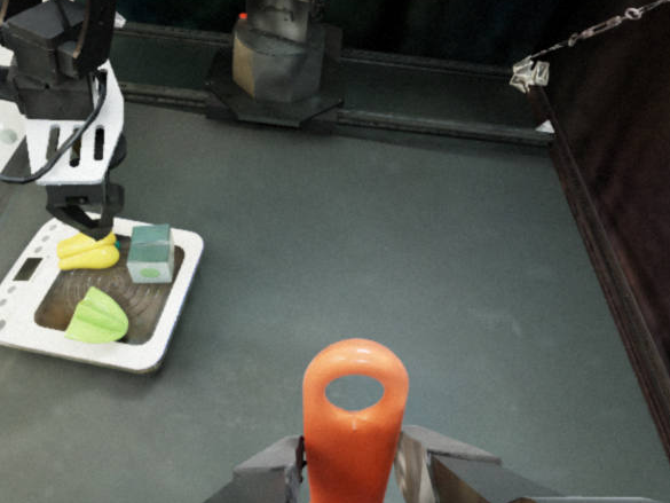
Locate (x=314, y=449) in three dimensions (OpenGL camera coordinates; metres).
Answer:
(-0.007, -0.050, -0.128)

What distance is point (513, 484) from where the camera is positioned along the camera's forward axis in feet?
0.305

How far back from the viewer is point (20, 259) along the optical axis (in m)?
0.457

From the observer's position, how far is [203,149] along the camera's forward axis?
61.4 centimetres

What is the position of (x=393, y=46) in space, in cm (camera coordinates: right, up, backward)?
(9.3, 36.2, -77.9)

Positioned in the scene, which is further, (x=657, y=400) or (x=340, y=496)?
(x=657, y=400)

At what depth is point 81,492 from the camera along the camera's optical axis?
381mm

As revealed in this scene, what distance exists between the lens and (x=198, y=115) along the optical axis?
652 mm

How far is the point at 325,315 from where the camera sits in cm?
50.2

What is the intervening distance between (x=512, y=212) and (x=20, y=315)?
575mm

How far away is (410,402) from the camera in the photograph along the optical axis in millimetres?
466

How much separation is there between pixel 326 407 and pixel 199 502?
334 millimetres

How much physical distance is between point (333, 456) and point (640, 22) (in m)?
0.666

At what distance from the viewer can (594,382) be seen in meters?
0.509

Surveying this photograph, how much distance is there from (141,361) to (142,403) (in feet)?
0.140

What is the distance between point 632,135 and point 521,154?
0.152 m

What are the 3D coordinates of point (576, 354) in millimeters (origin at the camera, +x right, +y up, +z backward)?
(247, -101, -524)

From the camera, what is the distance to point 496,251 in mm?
587

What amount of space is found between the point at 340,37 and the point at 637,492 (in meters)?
0.697
